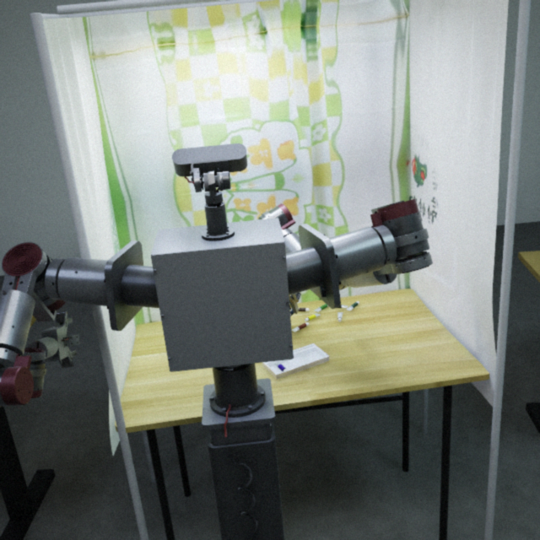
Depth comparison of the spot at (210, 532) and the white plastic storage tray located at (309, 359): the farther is the spot at (210, 532).
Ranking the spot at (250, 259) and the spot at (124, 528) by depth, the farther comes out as the spot at (124, 528).
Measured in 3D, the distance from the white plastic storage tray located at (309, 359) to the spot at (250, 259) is 0.69 m.
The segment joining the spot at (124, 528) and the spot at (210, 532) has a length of 0.33 m.
